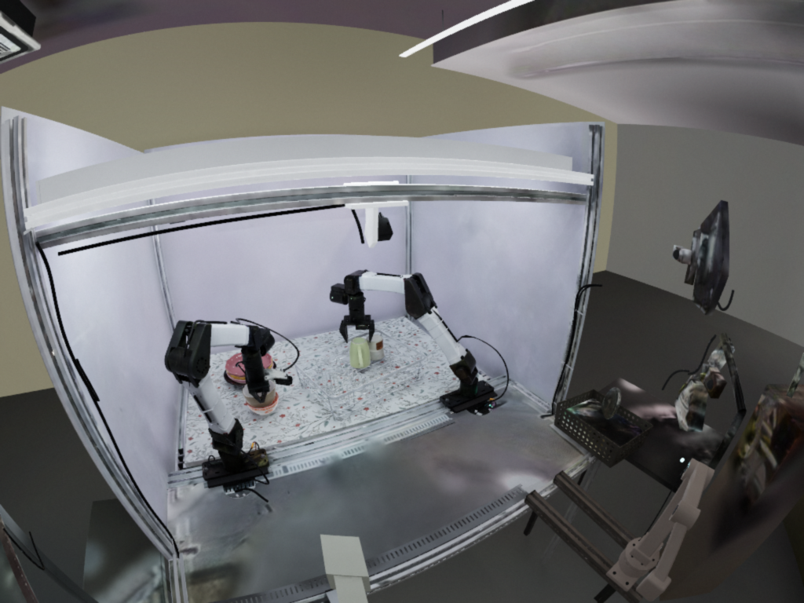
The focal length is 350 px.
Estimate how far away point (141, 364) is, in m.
0.844
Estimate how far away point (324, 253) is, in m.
1.617
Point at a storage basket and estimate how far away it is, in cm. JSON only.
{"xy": [600, 433], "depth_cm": 82.5}
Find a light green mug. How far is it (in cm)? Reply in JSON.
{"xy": [359, 355], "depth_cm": 129.9}
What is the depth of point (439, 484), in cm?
83.0
